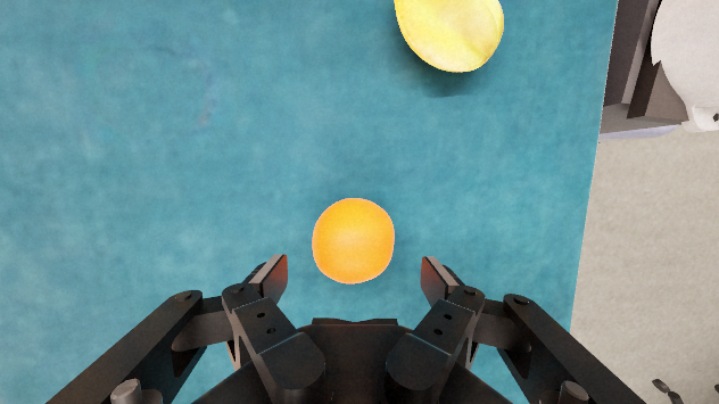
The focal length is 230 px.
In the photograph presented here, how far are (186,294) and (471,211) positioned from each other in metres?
0.250

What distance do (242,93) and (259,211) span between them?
0.117m

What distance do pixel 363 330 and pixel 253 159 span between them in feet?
0.688

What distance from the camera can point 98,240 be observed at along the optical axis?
24.2 centimetres

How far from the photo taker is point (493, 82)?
225 mm

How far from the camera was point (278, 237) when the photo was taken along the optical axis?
246 mm

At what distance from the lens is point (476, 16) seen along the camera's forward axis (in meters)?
0.162

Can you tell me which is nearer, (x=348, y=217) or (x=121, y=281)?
(x=348, y=217)

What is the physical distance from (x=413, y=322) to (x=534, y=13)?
1.128 feet

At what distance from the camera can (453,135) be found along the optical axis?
23.3 centimetres

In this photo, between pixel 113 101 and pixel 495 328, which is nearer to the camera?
pixel 495 328

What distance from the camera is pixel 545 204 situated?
0.813 feet

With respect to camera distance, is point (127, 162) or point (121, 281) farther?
point (121, 281)

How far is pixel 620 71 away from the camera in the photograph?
0.237 meters

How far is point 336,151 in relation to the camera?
233mm

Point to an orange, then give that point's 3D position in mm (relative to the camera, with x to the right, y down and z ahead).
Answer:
[347, 240], at (-9, 30, 170)

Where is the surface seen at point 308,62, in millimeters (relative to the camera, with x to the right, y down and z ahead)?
(-48, -134, 218)

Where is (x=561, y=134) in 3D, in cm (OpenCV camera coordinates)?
(21.2, -7.0, 23.6)
